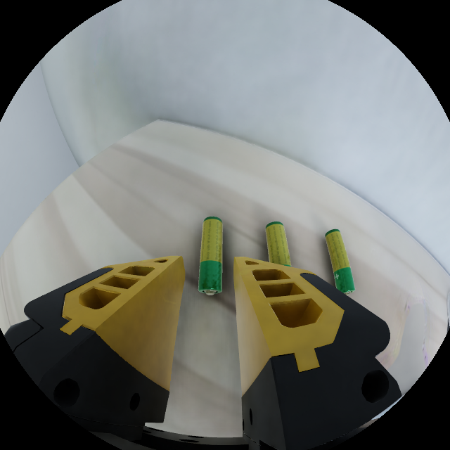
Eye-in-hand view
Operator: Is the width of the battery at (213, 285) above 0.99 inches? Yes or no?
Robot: no
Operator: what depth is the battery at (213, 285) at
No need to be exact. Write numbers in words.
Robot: three inches
